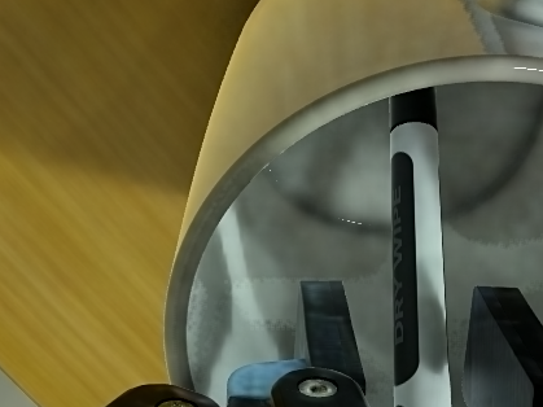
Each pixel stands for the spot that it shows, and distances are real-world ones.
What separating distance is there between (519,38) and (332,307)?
50 millimetres

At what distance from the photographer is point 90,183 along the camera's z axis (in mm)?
270

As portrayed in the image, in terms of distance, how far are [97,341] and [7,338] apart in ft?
0.089

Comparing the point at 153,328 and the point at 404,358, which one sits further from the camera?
the point at 153,328

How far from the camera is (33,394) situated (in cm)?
30.0

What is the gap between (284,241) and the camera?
0.794 ft

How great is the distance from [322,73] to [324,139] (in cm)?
11.5

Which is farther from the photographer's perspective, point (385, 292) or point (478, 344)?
point (385, 292)

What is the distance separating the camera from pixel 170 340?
5.80 inches

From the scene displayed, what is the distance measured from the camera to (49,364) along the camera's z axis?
0.969 ft

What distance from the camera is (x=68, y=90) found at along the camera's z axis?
0.258 meters

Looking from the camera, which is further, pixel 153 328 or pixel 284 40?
pixel 153 328

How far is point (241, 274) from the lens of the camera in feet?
0.684

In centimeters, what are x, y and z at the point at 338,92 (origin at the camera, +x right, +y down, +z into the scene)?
(0.9, -1.5, 13.1)

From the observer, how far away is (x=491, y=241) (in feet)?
0.808

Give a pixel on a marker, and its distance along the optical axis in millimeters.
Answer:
(416, 309), 186 millimeters

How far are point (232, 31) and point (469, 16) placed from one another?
112 millimetres

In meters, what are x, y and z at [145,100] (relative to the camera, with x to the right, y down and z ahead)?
(-0.033, -0.027, 0.259)
